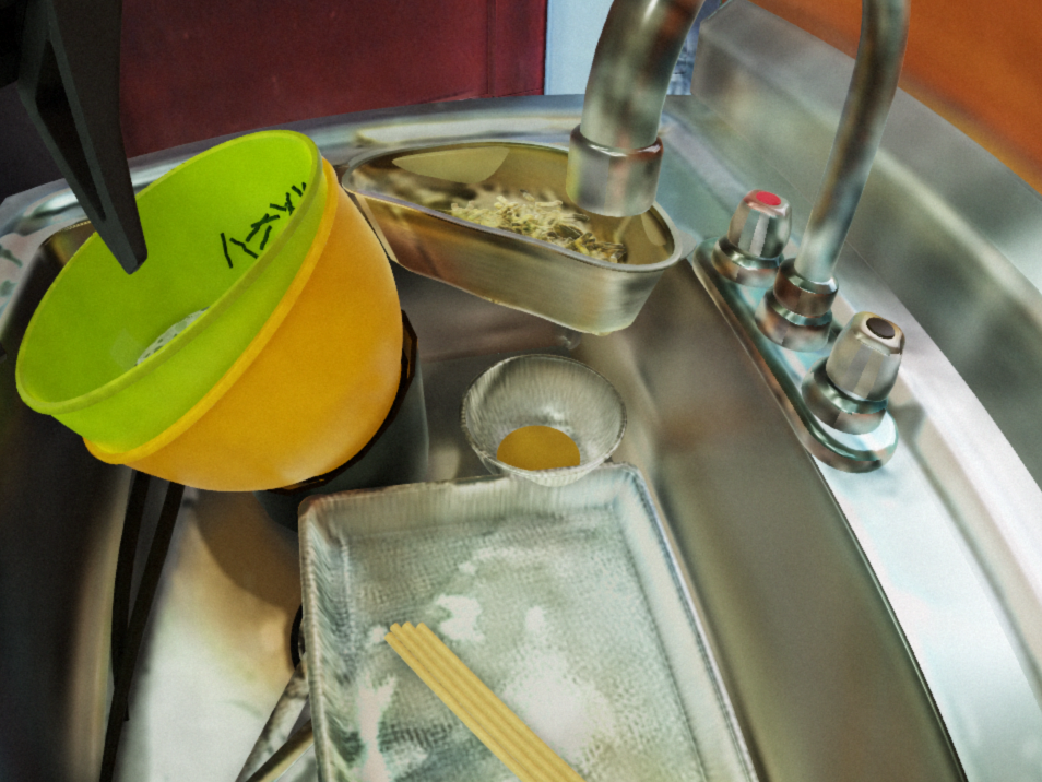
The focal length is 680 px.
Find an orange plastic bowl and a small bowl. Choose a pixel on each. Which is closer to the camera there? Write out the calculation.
Orange plastic bowl: at (311, 384), depth: about 32.0 cm
Small bowl: at (585, 413), depth: about 49.8 cm
Comparison: 32.0 < 49.8
Answer: orange plastic bowl
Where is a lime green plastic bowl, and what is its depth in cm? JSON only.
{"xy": [134, 380], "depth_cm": 25.9}
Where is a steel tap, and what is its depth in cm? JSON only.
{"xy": [851, 431], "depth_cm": 25.3}
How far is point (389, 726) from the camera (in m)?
0.356
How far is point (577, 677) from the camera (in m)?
0.386
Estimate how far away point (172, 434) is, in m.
0.290
